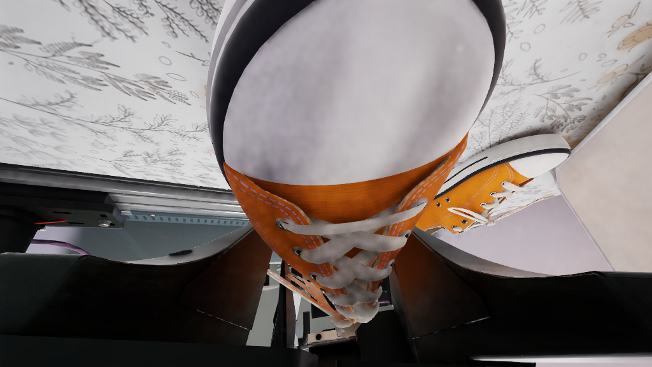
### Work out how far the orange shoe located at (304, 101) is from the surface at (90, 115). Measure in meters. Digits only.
0.224

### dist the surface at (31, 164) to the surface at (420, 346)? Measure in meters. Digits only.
0.362

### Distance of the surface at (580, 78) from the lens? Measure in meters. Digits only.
0.181

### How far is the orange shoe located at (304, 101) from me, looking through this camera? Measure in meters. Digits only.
0.036

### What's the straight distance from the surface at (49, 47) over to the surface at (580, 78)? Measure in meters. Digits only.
0.382

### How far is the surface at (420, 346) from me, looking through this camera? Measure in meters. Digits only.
0.100

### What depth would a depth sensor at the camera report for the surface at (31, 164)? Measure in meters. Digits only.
0.207

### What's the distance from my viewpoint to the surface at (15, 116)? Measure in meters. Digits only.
0.159

